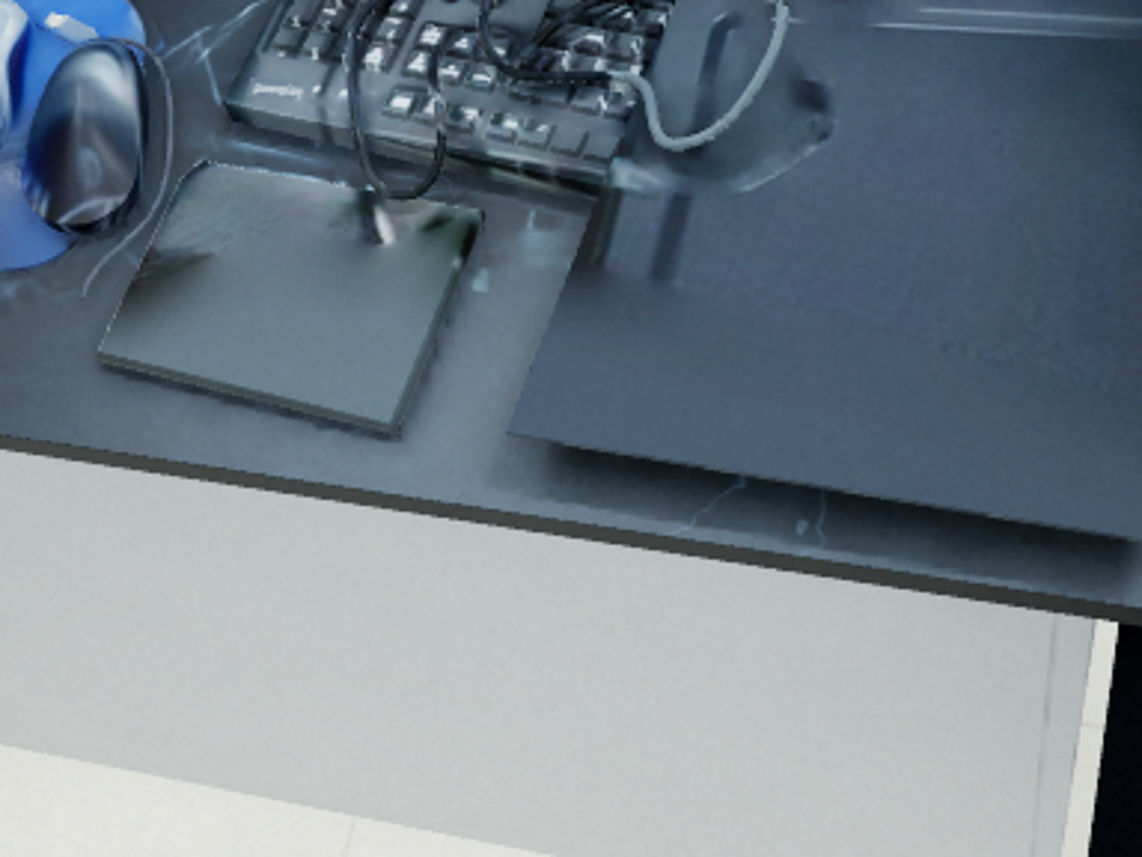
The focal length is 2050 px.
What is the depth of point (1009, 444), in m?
0.963
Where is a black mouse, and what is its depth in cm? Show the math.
Position in the image: (90, 99)
Edges: (30, 130), (148, 140)
Size in the image = sqrt((148 - 30)^2 + (140 - 130)^2) = 118 px
Actual size ≈ 6.9 cm
Distance = focal length * actual size / size in the image = 2050 * 6.9 / 118 = 119.9 cm
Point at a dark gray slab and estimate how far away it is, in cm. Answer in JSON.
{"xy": [331, 325], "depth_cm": 109.6}
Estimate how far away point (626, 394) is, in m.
1.016
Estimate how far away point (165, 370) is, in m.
1.105
